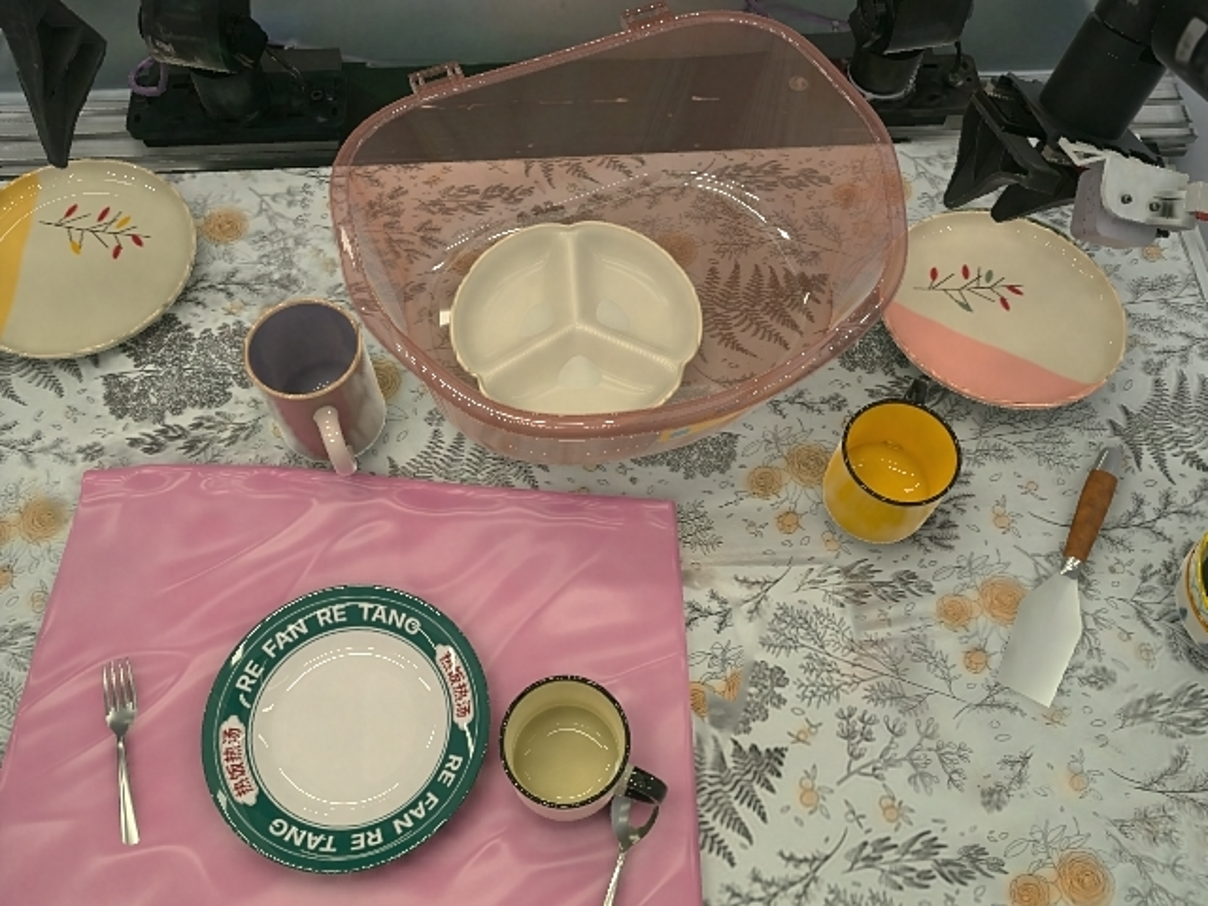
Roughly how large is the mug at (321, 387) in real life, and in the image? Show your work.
True size: about 13.1 cm
Edge pixels: (280, 303), (356, 456)
Size in pixels = sqrt((356 - 280)^2 + (456 - 303)^2) = 171 px
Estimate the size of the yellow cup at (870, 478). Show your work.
True size: about 11.3 cm
Edge pixels: (824, 505), (954, 432)
Size in pixels = sqrt((954 - 824)^2 + (505 - 432)^2) = 149 px
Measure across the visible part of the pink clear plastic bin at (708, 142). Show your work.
True size: about 42.1 cm
Edge pixels: (358, 315), (896, 157)
Size in pixels = sqrt((896 - 358)^2 + (315 - 157)^2) = 561 px
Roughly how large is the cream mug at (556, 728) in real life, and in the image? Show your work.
True size: about 9.4 cm
Edge pixels: (531, 685), (602, 806)
Size in pixels = sqrt((602 - 531)^2 + (806 - 685)^2) = 140 px
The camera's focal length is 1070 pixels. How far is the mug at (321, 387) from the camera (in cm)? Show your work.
Depth = focal length * true size / size in pixels = 1070 * 13.1 / 171 = 82.0 cm
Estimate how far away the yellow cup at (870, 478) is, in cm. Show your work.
Depth = focal length * true size / size in pixels = 1070 * 11.3 / 149 = 81.1 cm
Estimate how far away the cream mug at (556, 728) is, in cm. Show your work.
Depth = focal length * true size / size in pixels = 1070 * 9.4 / 140 = 71.8 cm
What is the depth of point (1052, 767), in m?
0.776
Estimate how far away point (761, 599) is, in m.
0.827
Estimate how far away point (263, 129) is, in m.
0.994
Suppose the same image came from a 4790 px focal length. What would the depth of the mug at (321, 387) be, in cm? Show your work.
Depth = focal length * true size / size in pixels = 4790 * 13.1 / 171 = 367.0 cm
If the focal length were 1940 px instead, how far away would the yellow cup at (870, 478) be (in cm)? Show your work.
Depth = focal length * true size / size in pixels = 1940 * 11.3 / 149 = 147.1 cm
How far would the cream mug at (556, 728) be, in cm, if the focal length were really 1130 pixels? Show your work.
Depth = focal length * true size / size in pixels = 1130 * 9.4 / 140 = 75.9 cm
